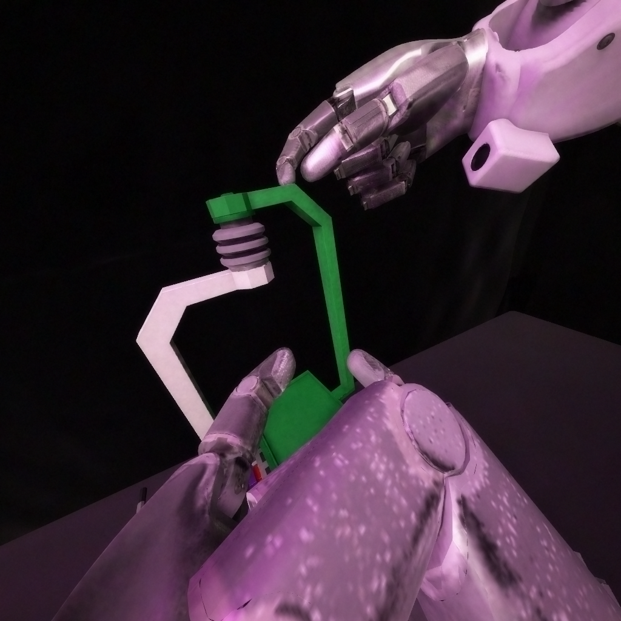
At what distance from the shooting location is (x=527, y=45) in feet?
0.494

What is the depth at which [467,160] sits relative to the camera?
17.2 centimetres

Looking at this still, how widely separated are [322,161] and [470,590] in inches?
6.88

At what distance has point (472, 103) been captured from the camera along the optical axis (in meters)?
0.163

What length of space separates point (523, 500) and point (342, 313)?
20.6cm

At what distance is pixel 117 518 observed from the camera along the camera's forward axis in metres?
0.281

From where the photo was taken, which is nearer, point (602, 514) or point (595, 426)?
point (602, 514)

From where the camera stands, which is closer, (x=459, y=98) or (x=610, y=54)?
(x=610, y=54)

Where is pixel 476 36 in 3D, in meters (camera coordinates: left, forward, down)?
(-0.116, 0.146, -0.191)

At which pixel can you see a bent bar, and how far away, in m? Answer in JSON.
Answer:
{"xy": [173, 298], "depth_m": 0.142}

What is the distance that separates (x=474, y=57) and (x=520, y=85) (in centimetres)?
3.8

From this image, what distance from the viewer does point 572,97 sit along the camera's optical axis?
135mm

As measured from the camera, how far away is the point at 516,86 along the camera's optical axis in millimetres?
138

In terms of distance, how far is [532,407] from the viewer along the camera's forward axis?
31.5cm

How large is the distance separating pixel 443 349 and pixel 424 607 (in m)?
0.502

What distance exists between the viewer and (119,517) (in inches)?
11.08

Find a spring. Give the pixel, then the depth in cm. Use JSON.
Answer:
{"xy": [236, 250], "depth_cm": 14.4}

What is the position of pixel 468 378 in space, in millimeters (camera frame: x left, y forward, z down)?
(-284, 376, 123)
